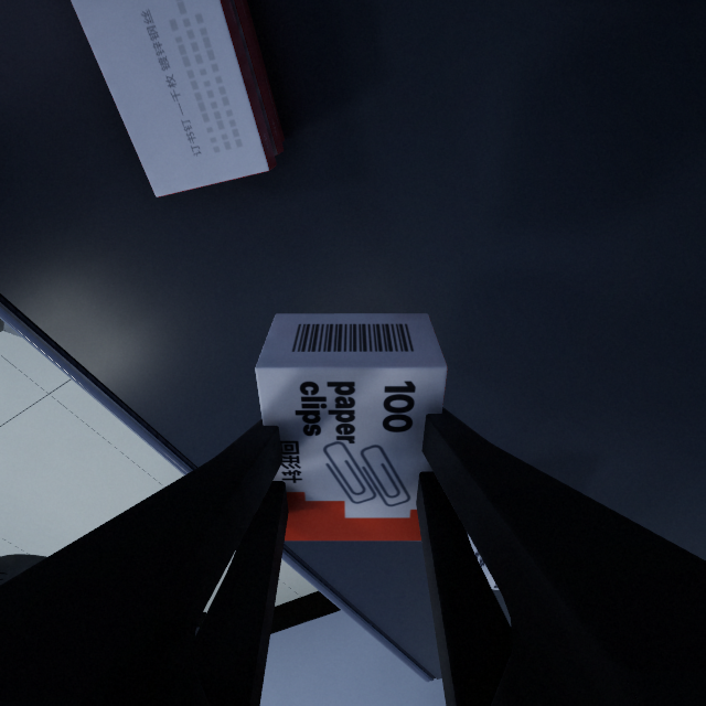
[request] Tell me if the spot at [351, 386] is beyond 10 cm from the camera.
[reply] no
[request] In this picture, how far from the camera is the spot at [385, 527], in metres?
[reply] 0.101
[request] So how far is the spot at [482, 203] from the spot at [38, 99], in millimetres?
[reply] 165
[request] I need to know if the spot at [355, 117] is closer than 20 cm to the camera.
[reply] yes
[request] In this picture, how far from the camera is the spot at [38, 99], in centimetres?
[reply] 14.6
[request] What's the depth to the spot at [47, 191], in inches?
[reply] 6.4
